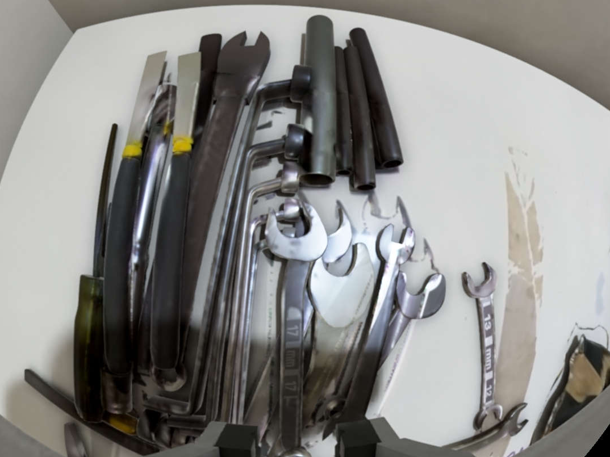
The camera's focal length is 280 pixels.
Query: Check whether the olive screwdriver near column 83, row 378 sits less than 3 inches away from the jaw tips. Yes or no?
Result: No.
Query: Tell me how the hand must move, in its own frame, to be at the grey combination spanner near column 295, row 279.
Result: Left by 0.0 inches; up by 2.1 inches; forward by 3.4 inches.
Query: hmm, the spot at column 166, row 371... left of my hand or right?
Result: Left.
Query: Estimate the left/right move needed to align the gripper with the small box spanner near column 358, row 135.
Result: Right by 1.8 inches.
Query: How much do I need to move up or down, in my own frame, to center the gripper on the scraper near column 177, row 176?
Result: Up by 4.6 inches.
Query: Along the direction of approach, how far does the small box spanner near column 358, row 135 lie ahead of the tips?
Result: 3.5 inches.
Query: Which way should you move, and how far in each direction, so you point directly at the smallest offset spanner near column 260, row 245?
Result: Left by 0.9 inches; up by 3.0 inches.
Query: What's the horizontal offset of the scraper near column 177, row 176 from the tool tip in this view?
Result: Left by 3.0 inches.
